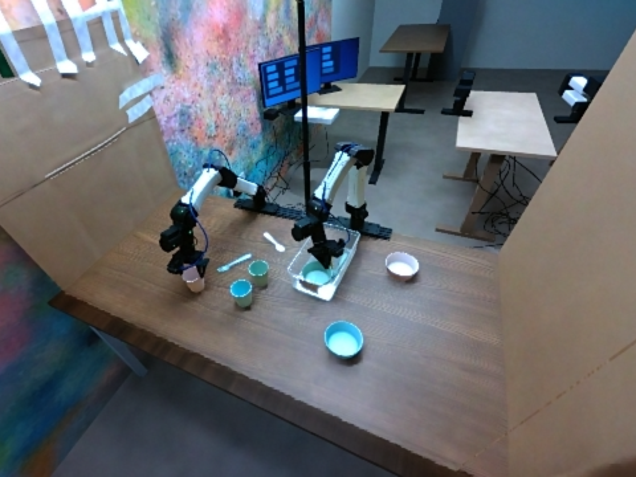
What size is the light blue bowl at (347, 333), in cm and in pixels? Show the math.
True size ≈ 12.2 cm
Opposite edges: (335, 322), (352, 356)
Size in the image = √((352 - 335)² + (356 - 322)²) = 38 px
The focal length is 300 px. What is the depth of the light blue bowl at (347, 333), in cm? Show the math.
Depth = focal length × true size / size in the image = 300 × 12.2 / 38 = 96.3 cm
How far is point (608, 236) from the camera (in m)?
0.60
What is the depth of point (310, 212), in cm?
110.0
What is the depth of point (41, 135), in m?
1.08
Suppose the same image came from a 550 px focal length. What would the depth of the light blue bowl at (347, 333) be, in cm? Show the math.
Depth = focal length × true size / size in the image = 550 × 12.2 / 38 = 176.6 cm
